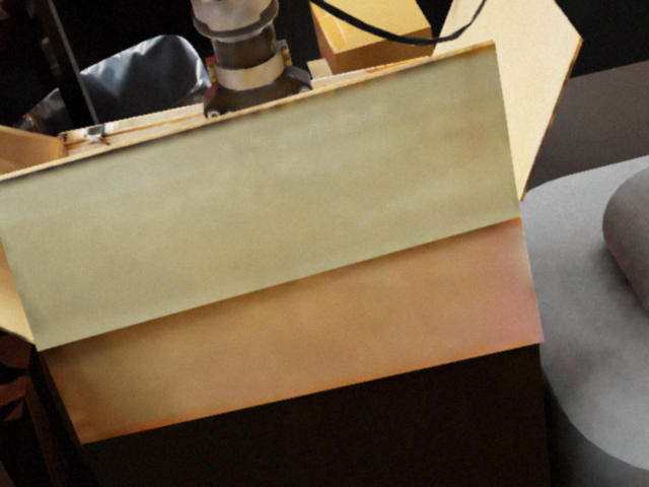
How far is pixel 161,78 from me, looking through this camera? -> Roughly 196.2 centimetres.
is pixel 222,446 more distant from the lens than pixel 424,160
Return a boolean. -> True
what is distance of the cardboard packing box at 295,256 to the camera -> 88.4 centimetres from the camera.
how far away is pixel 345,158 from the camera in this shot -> The camera is 83.9 centimetres from pixel 345,158.
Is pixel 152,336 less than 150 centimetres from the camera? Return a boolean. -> True
